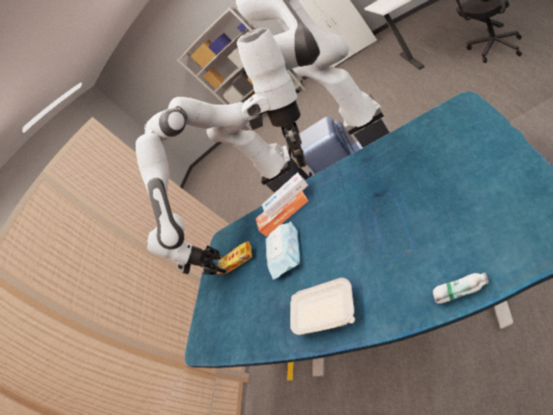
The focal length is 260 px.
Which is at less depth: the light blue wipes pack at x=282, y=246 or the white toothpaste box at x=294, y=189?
Looks like the light blue wipes pack.

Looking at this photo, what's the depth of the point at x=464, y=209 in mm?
Roughly 551 mm.

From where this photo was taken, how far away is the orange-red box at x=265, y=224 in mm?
That's 1035 mm.

